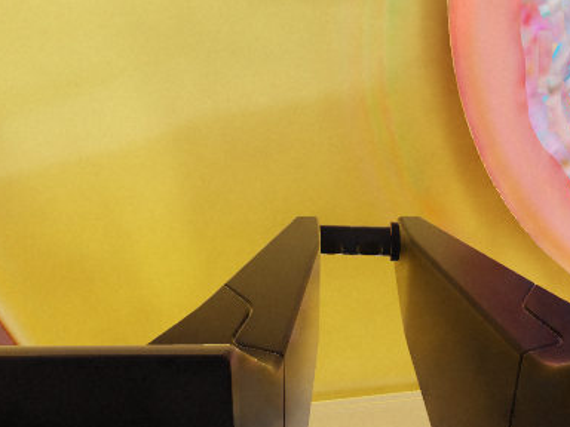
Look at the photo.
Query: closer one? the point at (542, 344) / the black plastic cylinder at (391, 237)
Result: The point at (542, 344).
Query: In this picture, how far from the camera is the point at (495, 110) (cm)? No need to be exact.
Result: 12cm.
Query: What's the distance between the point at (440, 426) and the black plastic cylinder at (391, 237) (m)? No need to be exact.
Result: 0.03m.
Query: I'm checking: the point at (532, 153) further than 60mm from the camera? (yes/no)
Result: Yes.
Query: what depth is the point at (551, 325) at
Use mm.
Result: 66mm.
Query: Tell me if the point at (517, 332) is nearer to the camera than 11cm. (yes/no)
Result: Yes.
